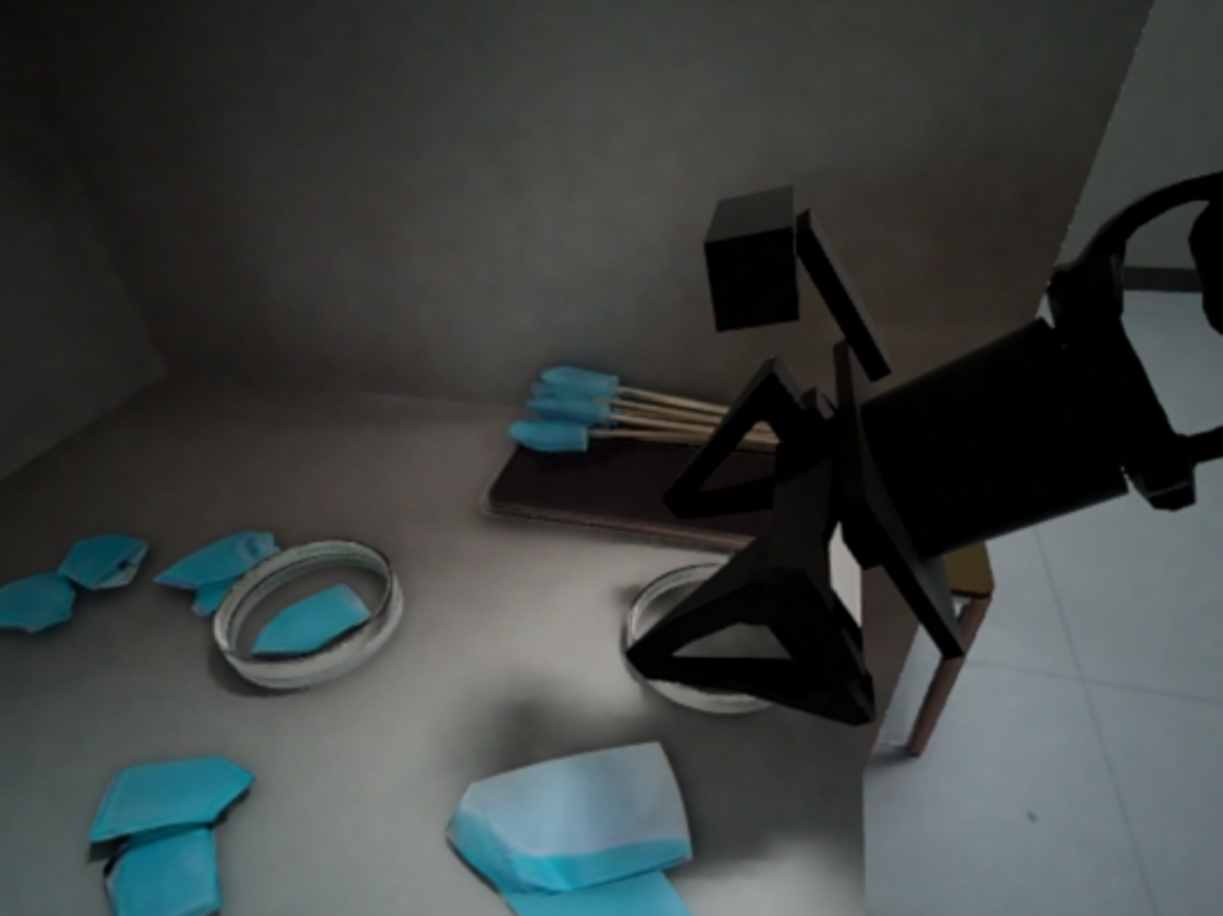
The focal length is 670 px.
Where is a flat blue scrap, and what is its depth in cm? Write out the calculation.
Location: (169, 901)
Edge pixels: (111, 898), (218, 885)
Span in the image = sqrt((218 - 111)^2 + (898 - 885)^2) = 108 px
Physical span ≈ 3.6 cm
Distance from the camera = focal length * physical span / span in the image = 670 * 3.6 / 108 = 22.3 cm
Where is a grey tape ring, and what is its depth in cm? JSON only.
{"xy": [252, 601], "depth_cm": 33.8}
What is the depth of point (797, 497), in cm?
19.8
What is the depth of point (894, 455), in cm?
19.8
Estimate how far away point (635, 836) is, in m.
0.235
